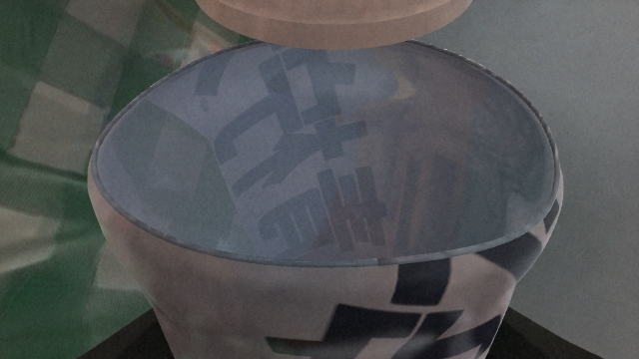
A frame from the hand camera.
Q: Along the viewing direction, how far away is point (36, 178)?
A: Approximately 18.7 centimetres.
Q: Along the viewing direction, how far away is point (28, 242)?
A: Approximately 18.6 centimetres.
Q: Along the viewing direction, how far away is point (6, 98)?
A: Approximately 18.7 centimetres.
